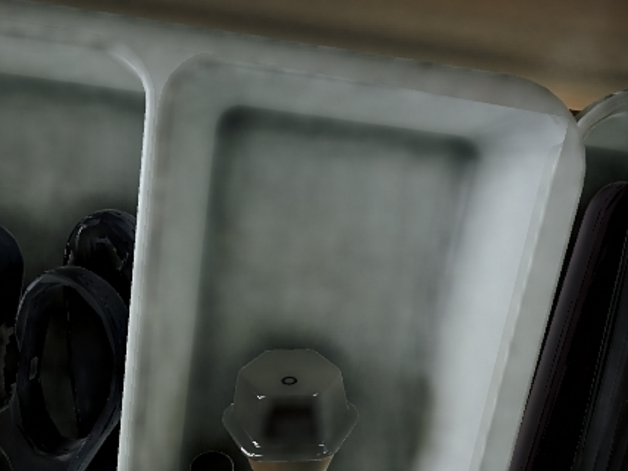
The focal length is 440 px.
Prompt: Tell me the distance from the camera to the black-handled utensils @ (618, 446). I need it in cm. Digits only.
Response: 13.0

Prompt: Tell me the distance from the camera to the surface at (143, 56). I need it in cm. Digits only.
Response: 9.8

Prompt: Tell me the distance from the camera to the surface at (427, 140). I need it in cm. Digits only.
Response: 14.6

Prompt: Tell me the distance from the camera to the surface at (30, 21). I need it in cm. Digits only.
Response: 9.6

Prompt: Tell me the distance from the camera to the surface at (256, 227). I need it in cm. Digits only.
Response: 15.0

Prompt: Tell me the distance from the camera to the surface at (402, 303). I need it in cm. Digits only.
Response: 15.6

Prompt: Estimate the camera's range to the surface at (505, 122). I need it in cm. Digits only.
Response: 11.9

